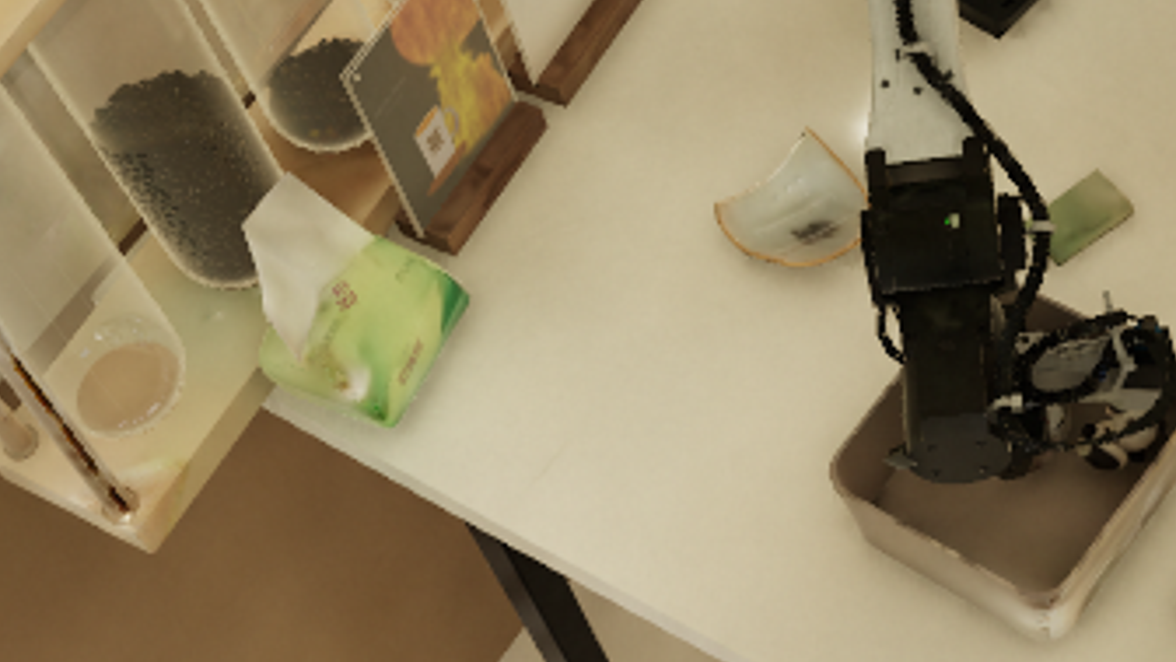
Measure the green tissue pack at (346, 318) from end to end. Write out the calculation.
Real size ~ 14.8 cm
Opposite edges: (255, 262), (430, 370)
Apparent size = sqrt((430 - 255)**2 + (370 - 262)**2) = 206 px
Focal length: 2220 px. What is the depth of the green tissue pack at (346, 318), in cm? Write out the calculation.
Distance from the camera = focal length * real size / apparent size = 2220 * 14.8 / 206 = 159.5 cm
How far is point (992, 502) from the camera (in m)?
1.423
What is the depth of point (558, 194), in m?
1.622
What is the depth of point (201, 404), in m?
1.555
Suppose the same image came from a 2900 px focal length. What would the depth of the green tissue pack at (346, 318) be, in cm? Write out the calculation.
Distance from the camera = focal length * real size / apparent size = 2900 * 14.8 / 206 = 208.3 cm
